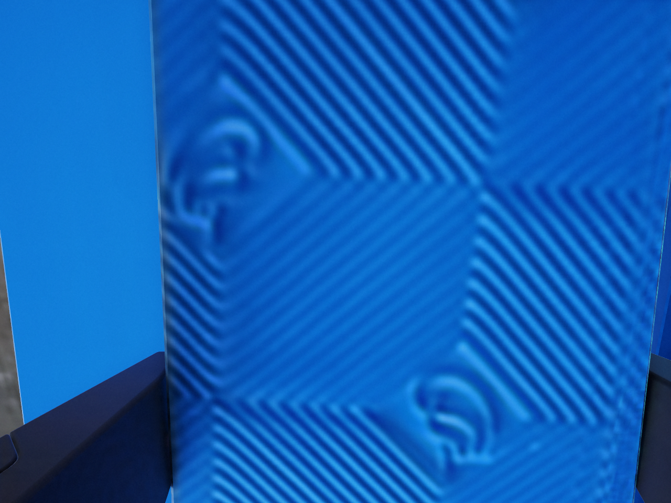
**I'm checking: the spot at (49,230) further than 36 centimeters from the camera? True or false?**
False

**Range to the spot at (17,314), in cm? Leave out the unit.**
16.8

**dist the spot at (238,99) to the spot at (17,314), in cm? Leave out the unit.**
11.7

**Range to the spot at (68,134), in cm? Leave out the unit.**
15.3

